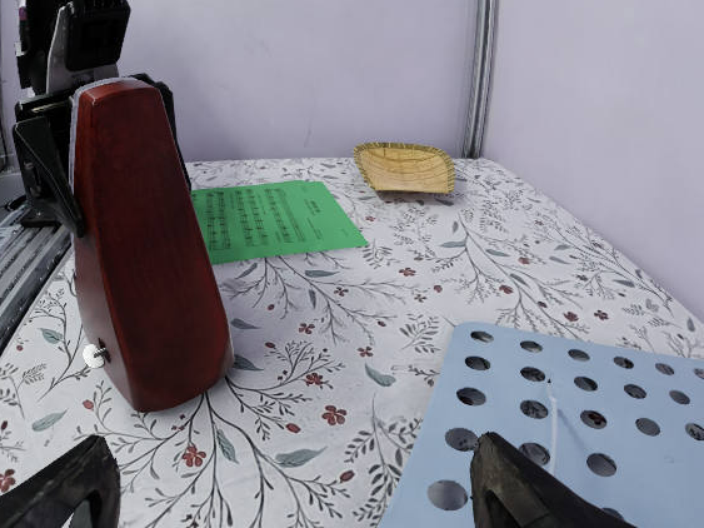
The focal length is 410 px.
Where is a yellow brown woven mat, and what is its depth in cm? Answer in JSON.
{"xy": [394, 157], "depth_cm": 71.8}
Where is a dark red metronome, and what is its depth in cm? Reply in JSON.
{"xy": [119, 158], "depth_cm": 18.9}
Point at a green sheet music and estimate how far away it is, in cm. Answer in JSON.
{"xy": [294, 213], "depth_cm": 53.2}
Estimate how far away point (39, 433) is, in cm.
21.9
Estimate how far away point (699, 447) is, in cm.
14.7
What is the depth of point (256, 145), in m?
0.805
